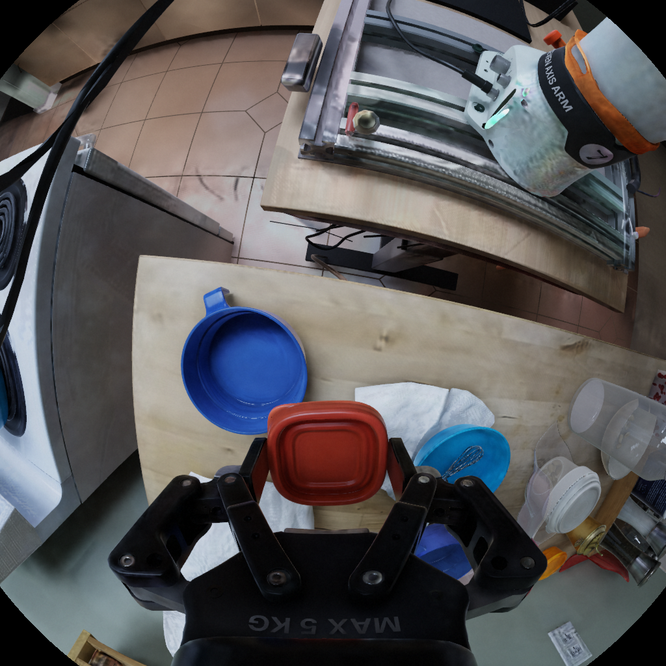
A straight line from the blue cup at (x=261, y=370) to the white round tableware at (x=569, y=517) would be 41.2cm long.
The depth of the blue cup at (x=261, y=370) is 26.5cm.
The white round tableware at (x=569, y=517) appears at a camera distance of 21.9cm.
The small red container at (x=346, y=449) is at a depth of 15.2cm.
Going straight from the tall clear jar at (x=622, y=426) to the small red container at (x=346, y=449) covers 31.3cm.
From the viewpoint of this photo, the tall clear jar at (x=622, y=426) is 18.8cm away.
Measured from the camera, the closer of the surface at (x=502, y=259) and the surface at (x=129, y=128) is the surface at (x=502, y=259).
